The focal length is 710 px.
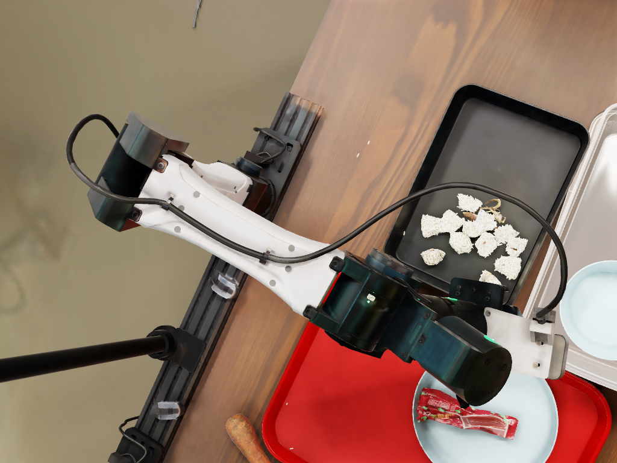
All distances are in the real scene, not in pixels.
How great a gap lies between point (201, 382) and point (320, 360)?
0.196 m

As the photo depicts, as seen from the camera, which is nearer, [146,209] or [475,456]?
[146,209]

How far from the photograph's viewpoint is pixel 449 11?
100.4 centimetres

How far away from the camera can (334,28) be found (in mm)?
1057

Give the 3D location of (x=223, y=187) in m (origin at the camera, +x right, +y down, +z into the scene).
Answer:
(-0.098, -0.051, 0.824)

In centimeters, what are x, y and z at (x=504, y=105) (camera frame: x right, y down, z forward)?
(26.5, -17.0, 95.9)

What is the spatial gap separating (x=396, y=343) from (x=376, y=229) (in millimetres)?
401

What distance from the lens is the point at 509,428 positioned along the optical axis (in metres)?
0.923

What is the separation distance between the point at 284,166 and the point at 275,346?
0.265 meters

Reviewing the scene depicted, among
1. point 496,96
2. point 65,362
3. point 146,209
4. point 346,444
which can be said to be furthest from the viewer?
point 346,444

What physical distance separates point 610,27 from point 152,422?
0.862m

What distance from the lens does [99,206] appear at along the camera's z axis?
0.606 meters

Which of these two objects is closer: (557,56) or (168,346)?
(557,56)

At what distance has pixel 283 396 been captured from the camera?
1.032 meters

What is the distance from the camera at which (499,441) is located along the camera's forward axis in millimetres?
935

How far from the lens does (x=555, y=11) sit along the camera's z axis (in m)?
0.959

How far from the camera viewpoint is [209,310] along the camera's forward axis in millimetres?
1068
